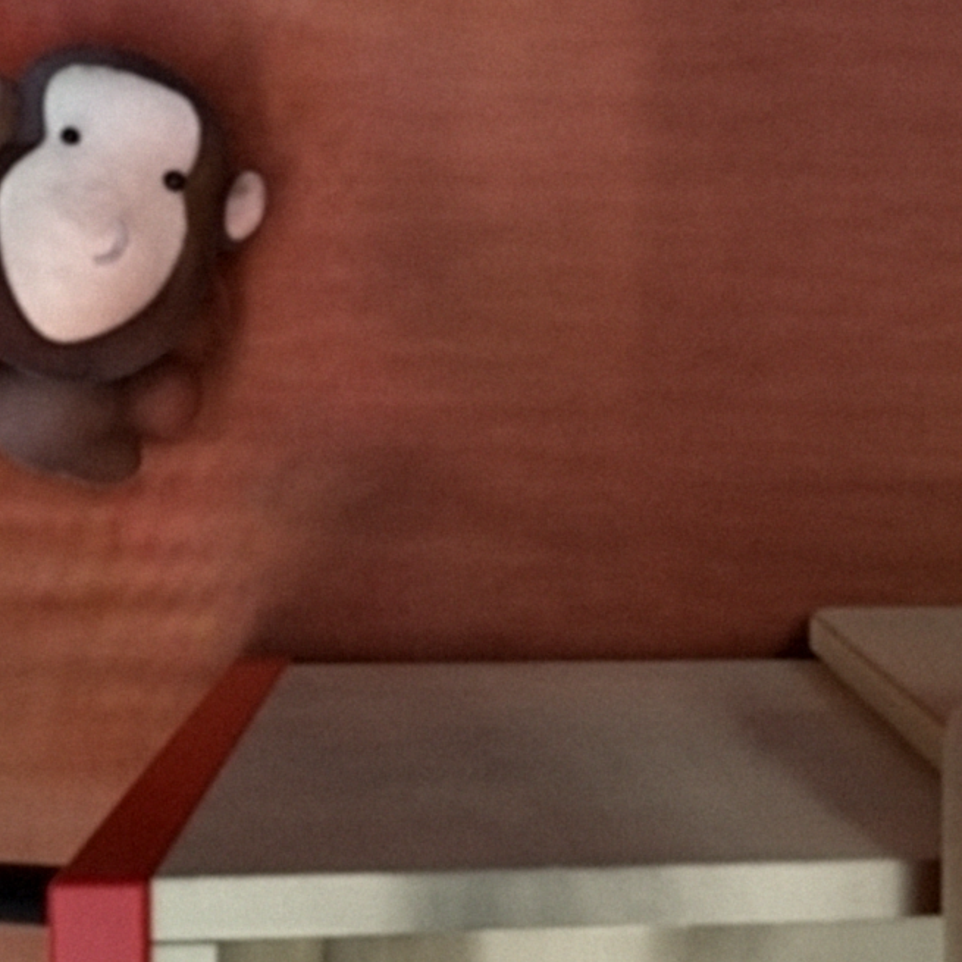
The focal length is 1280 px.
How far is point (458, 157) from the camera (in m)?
0.205
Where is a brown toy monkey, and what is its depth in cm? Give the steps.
Position in the image: (122, 221)
Endpoints: (100, 485), (105, 45)
Apparent span = sqrt((105 - 100)^2 + (485 - 45)^2) = 440 px
True span: about 6.2 cm
Depth = focal length * true span / apparent span = 1280 * 6.2 / 440 = 18.0 cm
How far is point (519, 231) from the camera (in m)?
0.206
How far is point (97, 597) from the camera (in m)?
0.203
